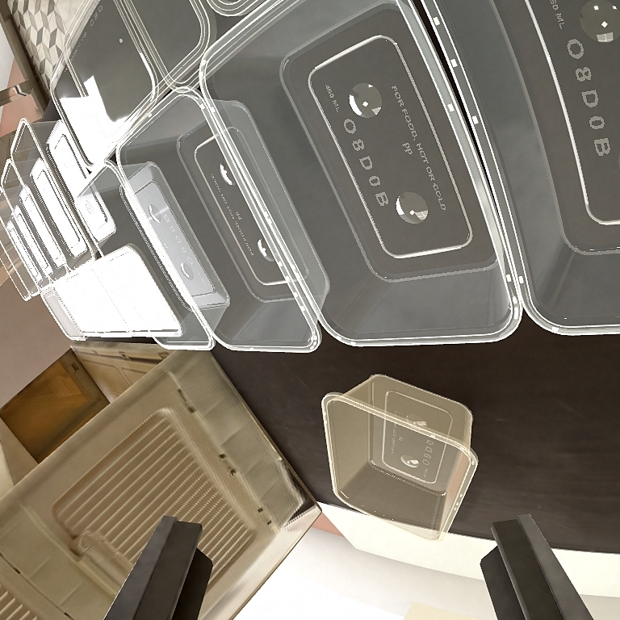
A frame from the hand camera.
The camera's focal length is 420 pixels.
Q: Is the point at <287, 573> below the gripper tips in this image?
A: yep
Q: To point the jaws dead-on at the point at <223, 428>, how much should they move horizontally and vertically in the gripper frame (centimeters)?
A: 13.0 centimeters to the left, then 15.0 centimeters down
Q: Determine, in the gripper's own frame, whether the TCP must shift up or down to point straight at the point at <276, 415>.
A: down
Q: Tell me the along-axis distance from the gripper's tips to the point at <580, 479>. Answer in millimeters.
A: roughly 116 millimeters
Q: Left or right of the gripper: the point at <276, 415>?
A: left
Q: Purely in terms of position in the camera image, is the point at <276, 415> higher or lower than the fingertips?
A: higher
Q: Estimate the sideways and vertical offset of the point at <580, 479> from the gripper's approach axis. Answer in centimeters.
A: 17.5 centimeters to the right, then 9.8 centimeters down
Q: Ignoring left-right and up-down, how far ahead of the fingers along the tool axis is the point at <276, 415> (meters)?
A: roughly 0.289 meters
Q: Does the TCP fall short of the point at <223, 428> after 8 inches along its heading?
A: yep
